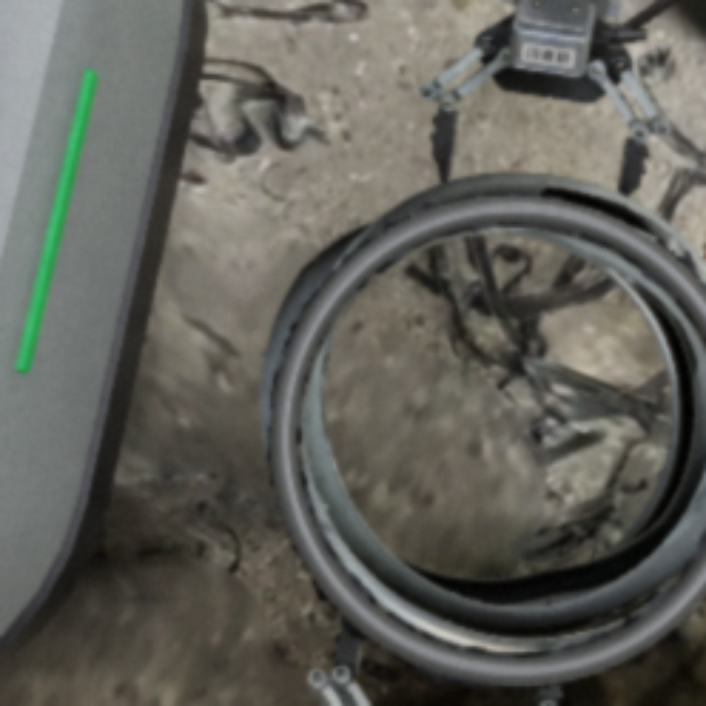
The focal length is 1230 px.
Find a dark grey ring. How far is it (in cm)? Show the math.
Location: (374, 619)
Opposite edges: (490, 685), (540, 196)
Size in the image = sqrt((540 - 490)^2 + (685 - 196)^2) = 492 px
Real size: about 25.0 cm
Distance from the camera = focal length * real size / size in the image = 1230 * 25.0 / 492 = 62.5 cm
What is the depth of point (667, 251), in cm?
64.0
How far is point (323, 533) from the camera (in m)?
0.635
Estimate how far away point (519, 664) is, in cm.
61.6
